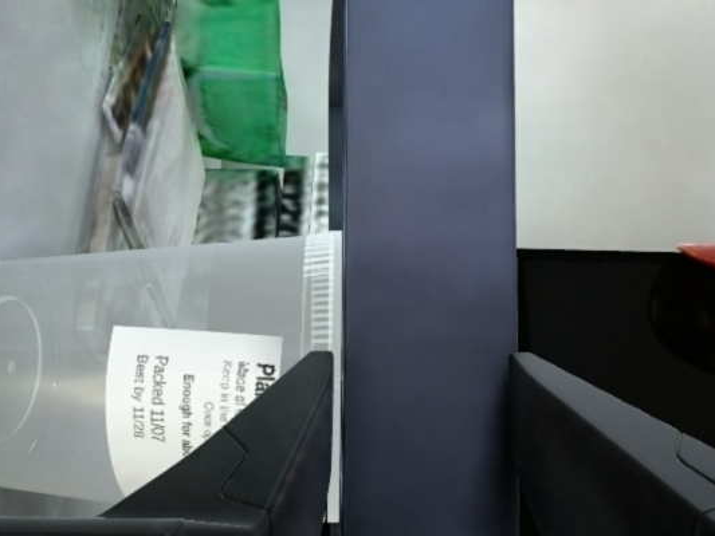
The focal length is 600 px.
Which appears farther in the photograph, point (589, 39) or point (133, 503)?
point (589, 39)

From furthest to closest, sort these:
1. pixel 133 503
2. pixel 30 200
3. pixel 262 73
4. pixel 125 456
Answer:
pixel 262 73 → pixel 30 200 → pixel 125 456 → pixel 133 503

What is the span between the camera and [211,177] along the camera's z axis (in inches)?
22.25

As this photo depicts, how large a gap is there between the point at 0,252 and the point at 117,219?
0.102 m

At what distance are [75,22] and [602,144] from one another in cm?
62.7

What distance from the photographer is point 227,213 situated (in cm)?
55.4

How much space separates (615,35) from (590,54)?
45 mm

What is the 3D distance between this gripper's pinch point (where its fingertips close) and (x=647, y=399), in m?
0.383

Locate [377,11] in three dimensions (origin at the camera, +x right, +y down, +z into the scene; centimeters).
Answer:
(0.4, -4.6, 10.8)

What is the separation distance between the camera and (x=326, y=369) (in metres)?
0.095

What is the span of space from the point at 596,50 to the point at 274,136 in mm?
484

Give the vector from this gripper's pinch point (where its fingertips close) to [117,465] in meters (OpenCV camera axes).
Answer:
(-0.085, 0.043, 0.079)

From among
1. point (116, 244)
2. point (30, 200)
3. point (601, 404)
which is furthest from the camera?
point (116, 244)

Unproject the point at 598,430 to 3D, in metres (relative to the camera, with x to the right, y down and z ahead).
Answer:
(0.030, 0.020, 0.075)

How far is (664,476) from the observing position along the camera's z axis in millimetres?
64

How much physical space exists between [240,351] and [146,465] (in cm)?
4.8

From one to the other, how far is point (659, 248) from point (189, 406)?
66.2cm

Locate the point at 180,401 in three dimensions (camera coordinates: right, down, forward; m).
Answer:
(-0.054, 0.041, 0.182)

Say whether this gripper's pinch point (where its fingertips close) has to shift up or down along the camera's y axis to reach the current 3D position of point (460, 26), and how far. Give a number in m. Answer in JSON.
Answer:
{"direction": "up", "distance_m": 0.064}

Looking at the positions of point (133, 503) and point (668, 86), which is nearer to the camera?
point (133, 503)

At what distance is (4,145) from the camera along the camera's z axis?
9.01 inches

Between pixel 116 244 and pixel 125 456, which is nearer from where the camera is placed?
pixel 125 456

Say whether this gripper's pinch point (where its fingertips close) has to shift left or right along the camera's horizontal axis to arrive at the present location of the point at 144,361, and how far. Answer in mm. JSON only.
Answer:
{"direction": "left", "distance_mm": 75}

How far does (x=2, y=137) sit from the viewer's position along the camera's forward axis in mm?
227

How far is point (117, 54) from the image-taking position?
343 millimetres

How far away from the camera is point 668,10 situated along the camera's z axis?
80.0 cm

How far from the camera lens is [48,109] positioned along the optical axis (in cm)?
26.5
